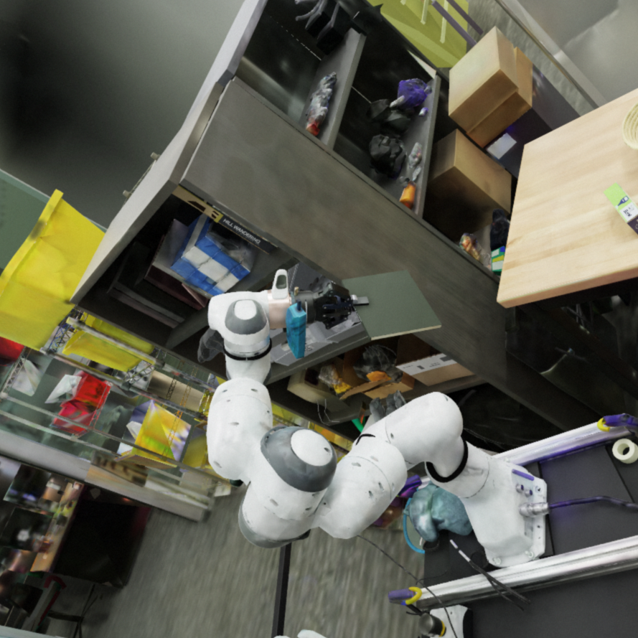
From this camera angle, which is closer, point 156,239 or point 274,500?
point 274,500

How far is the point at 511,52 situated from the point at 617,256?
3.868 feet

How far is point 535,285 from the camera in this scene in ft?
4.601

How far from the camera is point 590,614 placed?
3.316 feet

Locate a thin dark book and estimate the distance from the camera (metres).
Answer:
(398,295), 1.294 metres

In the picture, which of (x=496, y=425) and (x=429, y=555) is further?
(x=496, y=425)

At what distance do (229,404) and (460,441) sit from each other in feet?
1.560

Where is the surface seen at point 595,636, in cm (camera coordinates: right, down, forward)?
(49.1, 56.4, 98.8)

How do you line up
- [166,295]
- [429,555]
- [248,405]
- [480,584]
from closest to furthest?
[248,405] < [480,584] < [429,555] < [166,295]

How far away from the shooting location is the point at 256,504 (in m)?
0.838

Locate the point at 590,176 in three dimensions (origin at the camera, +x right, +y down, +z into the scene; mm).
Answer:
(701, -367, 1429)

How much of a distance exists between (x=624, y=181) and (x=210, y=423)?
1.127 meters

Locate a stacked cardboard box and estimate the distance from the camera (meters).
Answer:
(494, 53), 1.972 meters

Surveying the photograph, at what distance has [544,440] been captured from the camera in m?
1.219

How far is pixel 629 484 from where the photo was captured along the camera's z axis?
106.9 cm

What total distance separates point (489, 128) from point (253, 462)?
170.2cm

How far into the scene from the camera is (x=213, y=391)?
228.6cm

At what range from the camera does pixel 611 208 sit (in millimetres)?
1326

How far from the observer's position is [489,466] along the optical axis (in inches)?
45.38
